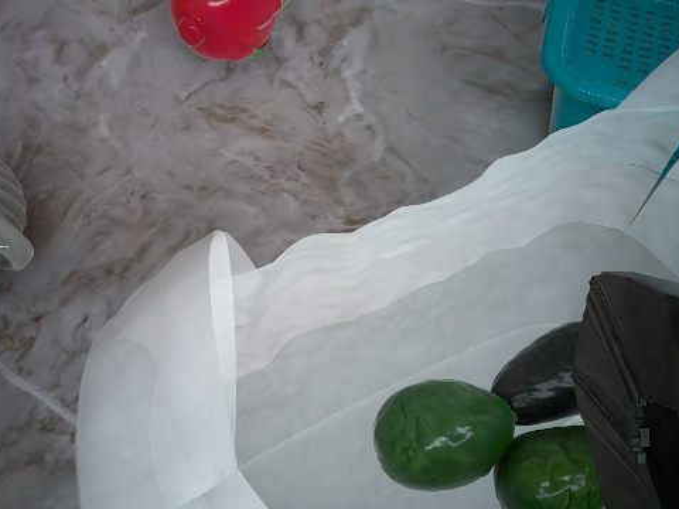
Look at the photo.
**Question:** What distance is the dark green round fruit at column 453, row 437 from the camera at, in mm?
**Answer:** 411 mm

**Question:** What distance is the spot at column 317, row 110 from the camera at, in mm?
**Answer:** 588 mm

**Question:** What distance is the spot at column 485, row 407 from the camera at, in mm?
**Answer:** 424 mm

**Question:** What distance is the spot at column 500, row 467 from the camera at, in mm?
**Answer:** 428 mm

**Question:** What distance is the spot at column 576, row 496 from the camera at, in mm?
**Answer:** 406 mm

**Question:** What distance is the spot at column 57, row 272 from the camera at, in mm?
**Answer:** 506 mm

